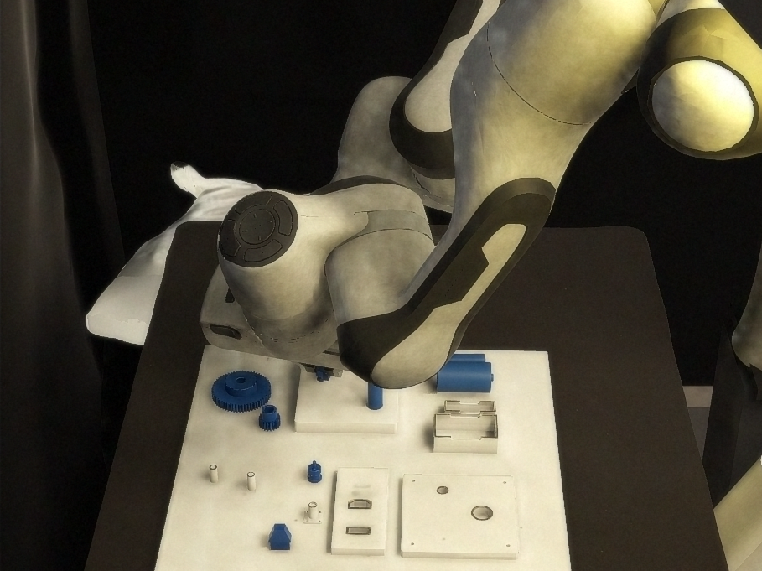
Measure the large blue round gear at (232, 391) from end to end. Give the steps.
Actual span ≈ 6.3 cm
Opposite edges: (212, 391), (271, 391)
Span in pixels = 271 - 212 = 59 px
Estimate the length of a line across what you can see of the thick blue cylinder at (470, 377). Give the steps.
Actual span ≈ 6.2 cm
Opposite edges: (436, 377), (493, 377)
Span in pixels = 493 - 436 = 57 px
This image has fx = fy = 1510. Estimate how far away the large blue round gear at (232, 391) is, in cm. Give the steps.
Distance = focal length * actual span / span in pixels = 1510 * 6.3 / 59 = 161.2 cm
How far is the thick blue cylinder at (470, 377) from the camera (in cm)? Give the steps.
Distance = focal length * actual span / span in pixels = 1510 * 6.2 / 57 = 164.2 cm
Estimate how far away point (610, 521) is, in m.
1.471
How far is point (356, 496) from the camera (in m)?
1.473
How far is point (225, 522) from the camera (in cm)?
145.0
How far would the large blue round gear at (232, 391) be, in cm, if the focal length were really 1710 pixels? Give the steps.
Distance = focal length * actual span / span in pixels = 1710 * 6.3 / 59 = 182.6 cm
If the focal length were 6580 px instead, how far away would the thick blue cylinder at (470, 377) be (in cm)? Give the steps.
Distance = focal length * actual span / span in pixels = 6580 * 6.2 / 57 = 715.7 cm
